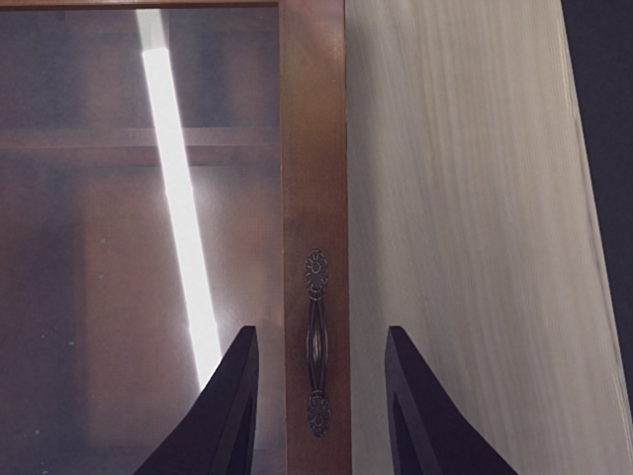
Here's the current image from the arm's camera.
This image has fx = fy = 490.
Along the viewing direction, how far away is the spot at pixel (390, 347), in metres? Tell me briefly.
The camera is separated from the spot at pixel (390, 347) by 0.116 m.

Along the viewing direction, how far away is the spot at pixel (423, 368), in metres? Tell me briefly.
The camera is separated from the spot at pixel (423, 368) by 0.100 m.

Along the viewing direction, how far away is the spot at pixel (283, 46), in metres? Tell me briefly.
The camera is separated from the spot at pixel (283, 46) by 0.156 m.

Along the viewing direction, how far away is the spot at pixel (249, 398), in metres? Tell me briefly.
The camera is separated from the spot at pixel (249, 398) by 0.112 m.

Along the viewing direction, how far away is the spot at pixel (306, 126), in metres? Tell me briefly.
The camera is separated from the spot at pixel (306, 126) by 0.157 m.

Along the viewing direction, how far away is the spot at pixel (311, 240), in metres? Tell me briefly.
The camera is separated from the spot at pixel (311, 240) by 0.157 m.

What's the depth of the spot at pixel (284, 269) in this frame, in metres? Tell me briefly.
Relative to the camera, the spot at pixel (284, 269) sits at a depth of 0.157 m.

How far apart are the spot at pixel (390, 347) and the spot at pixel (306, 126) in real space, point to point, in metres? Tell me briefly.
Going straight from the spot at pixel (390, 347) to the spot at pixel (306, 126) covers 0.077 m.

